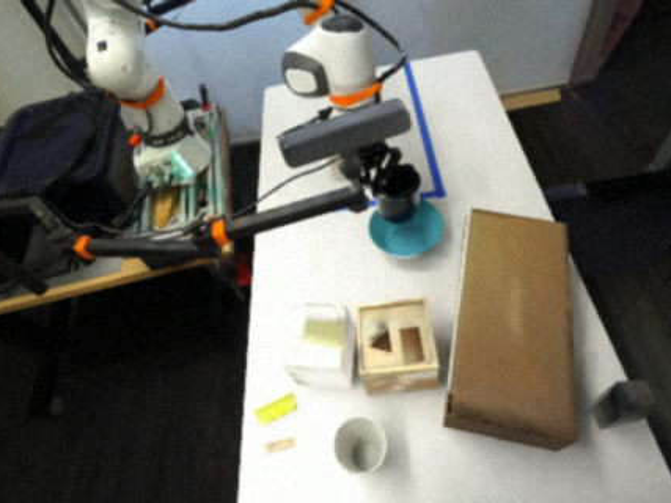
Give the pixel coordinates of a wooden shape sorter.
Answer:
(415, 376)

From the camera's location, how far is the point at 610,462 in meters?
0.714

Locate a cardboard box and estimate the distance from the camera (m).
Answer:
[509,310], 0.755 m

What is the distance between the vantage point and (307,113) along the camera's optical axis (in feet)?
4.573

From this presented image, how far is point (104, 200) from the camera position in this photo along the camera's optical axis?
1.067 m

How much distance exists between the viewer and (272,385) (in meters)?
0.897

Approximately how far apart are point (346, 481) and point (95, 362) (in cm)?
129.6

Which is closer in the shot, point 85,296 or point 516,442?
point 516,442

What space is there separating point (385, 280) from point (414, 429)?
336 millimetres

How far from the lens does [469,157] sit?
1.164 metres

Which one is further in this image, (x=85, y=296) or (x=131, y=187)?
(x=85, y=296)

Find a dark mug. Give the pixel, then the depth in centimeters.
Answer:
(395, 198), 87.9 centimeters

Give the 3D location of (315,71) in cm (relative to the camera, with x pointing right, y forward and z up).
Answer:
(-3.4, 71.3, 30.6)

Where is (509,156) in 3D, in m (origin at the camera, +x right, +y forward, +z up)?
(0.482, 1.141, 0.262)

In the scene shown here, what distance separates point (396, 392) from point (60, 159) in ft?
3.159

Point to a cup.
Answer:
[366, 440]

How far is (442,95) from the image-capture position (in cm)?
133.3

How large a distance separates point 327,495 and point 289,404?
0.594 ft

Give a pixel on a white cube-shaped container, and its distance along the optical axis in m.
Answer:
(327,359), 0.771 m

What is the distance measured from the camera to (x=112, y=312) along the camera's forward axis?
1.769m

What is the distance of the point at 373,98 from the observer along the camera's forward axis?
736 mm

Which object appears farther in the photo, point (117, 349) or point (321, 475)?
point (117, 349)
